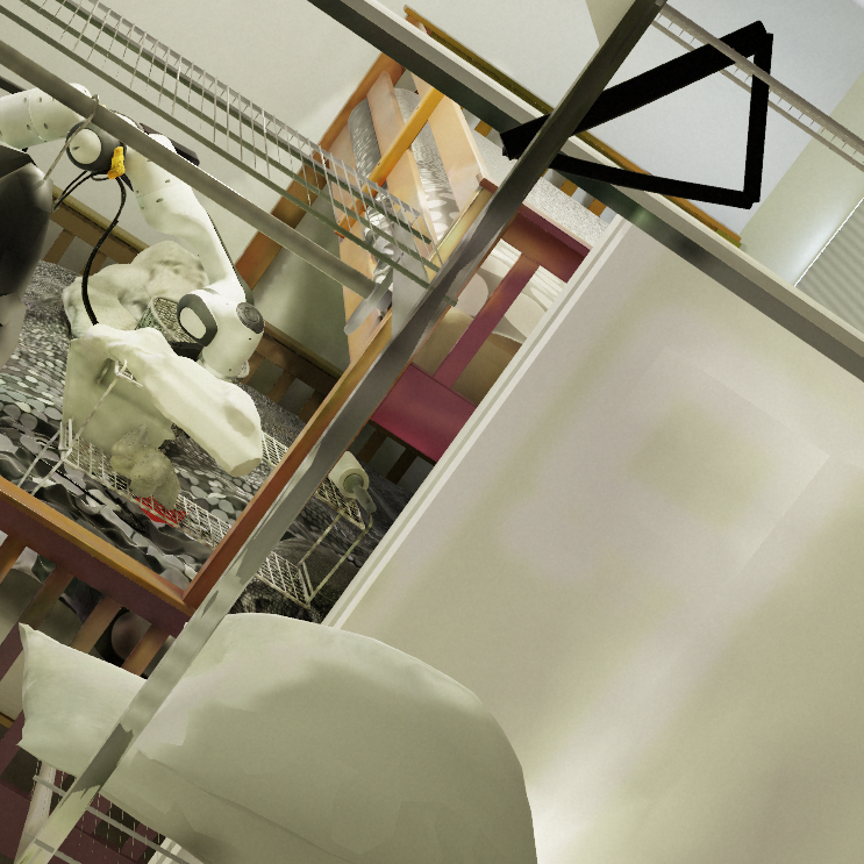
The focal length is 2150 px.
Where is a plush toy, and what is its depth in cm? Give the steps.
Pixel: (127, 451)
Endpoints: (129, 485), (168, 459)
Span in pixels = √((168 - 129)² + (485 - 459)²) = 47 px
Actual span ≈ 8.7 cm
Depth = focal length · actual span / span in pixels = 2150 · 8.7 / 47 = 398.0 cm
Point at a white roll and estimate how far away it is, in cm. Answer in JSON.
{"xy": [348, 486], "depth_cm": 409.3}
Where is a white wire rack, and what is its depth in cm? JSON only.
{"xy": [63, 452], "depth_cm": 391.4}
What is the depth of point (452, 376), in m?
3.613
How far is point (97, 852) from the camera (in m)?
3.910
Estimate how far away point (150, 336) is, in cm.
394.0
